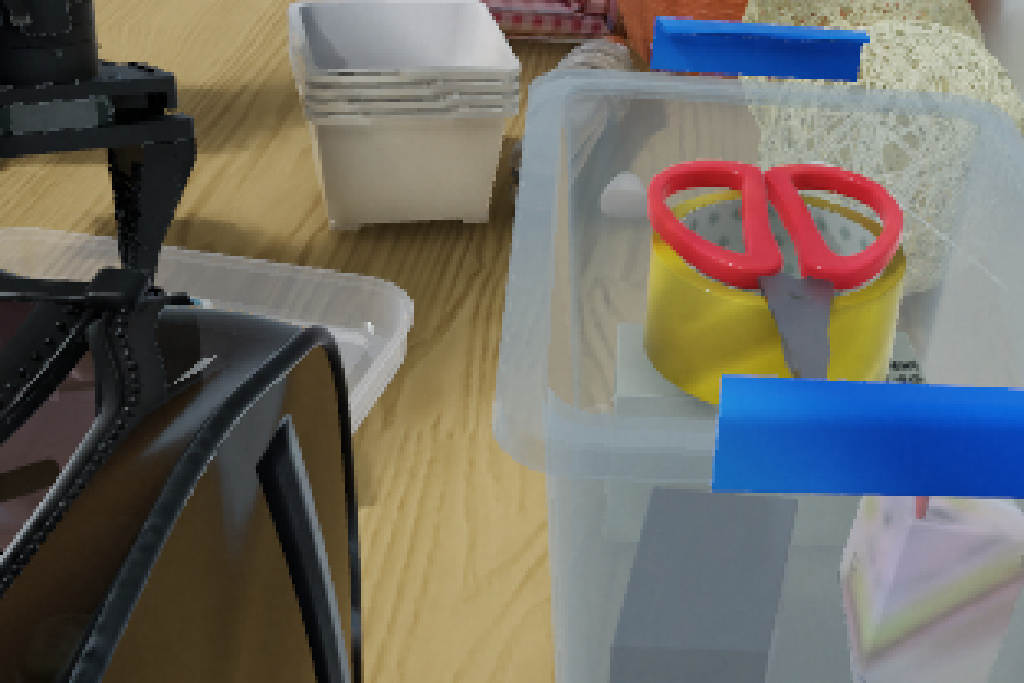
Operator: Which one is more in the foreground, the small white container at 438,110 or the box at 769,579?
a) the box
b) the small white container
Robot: a
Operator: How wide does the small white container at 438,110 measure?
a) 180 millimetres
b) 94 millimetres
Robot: b
